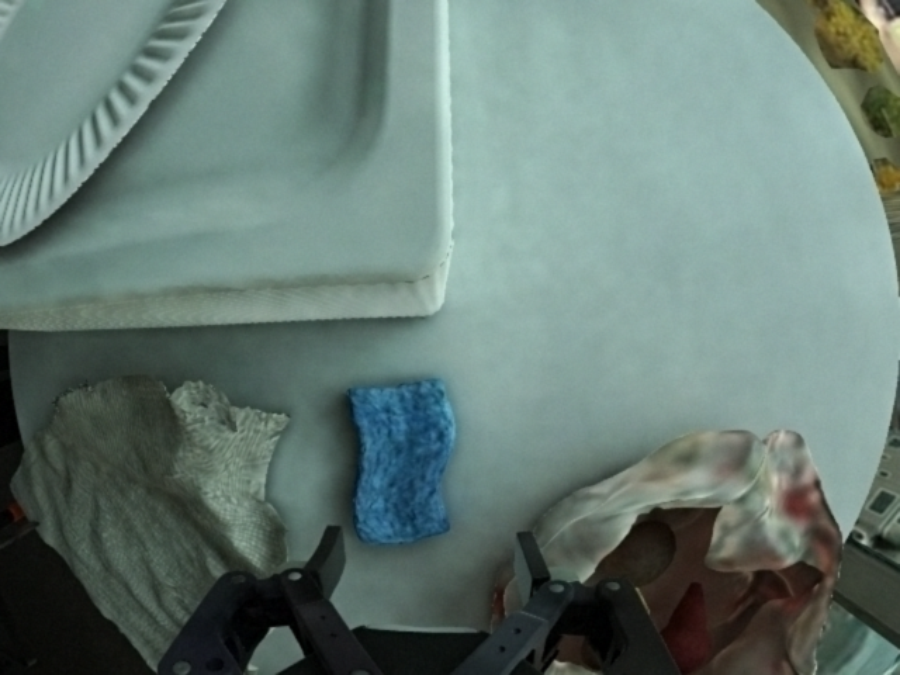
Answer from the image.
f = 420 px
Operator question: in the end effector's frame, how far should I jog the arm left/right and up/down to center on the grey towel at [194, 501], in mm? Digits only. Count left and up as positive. 168, -24
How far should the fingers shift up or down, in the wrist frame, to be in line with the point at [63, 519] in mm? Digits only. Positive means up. -92
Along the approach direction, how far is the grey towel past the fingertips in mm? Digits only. 57
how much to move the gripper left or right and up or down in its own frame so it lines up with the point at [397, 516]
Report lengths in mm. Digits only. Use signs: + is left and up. 26, -33
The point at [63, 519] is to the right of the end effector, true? No
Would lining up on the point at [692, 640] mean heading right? Yes
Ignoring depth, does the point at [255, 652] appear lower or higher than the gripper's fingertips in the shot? Lower
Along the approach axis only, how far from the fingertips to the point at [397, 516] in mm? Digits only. 82
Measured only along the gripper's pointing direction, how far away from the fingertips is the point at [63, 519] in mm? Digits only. 73
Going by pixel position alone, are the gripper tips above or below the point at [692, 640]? Above
